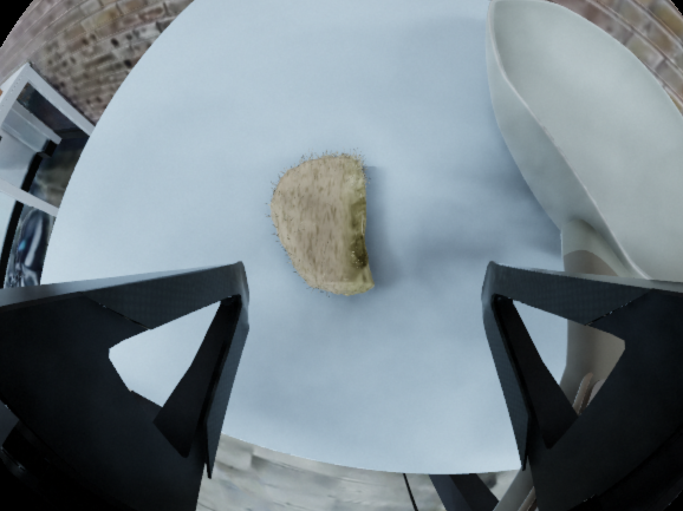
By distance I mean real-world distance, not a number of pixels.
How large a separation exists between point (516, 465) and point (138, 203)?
38.3cm

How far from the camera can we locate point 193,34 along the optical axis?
0.860 feet

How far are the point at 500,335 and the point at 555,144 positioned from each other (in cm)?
10.2

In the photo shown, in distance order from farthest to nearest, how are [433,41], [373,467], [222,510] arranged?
1. [222,510]
2. [433,41]
3. [373,467]

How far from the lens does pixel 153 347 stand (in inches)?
6.94

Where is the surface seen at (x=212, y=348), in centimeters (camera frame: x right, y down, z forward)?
(-3.6, 2.6, 6.9)

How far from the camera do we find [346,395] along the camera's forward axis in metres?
0.165

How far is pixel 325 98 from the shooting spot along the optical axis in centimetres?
21.6

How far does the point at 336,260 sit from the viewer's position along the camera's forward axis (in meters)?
0.154

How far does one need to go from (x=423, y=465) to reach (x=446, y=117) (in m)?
0.271

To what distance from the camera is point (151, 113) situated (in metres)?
0.229

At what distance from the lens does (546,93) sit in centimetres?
20.5

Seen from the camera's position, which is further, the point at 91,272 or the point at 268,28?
the point at 268,28

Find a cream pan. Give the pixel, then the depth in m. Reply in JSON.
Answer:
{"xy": [593, 102], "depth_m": 0.197}

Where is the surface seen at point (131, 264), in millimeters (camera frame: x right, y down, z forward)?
(-178, 8, 192)

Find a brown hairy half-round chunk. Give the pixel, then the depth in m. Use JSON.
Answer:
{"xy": [306, 223], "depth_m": 0.155}

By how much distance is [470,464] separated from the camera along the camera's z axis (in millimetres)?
147

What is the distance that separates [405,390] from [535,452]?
12.3cm

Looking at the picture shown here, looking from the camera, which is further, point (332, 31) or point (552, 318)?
point (332, 31)
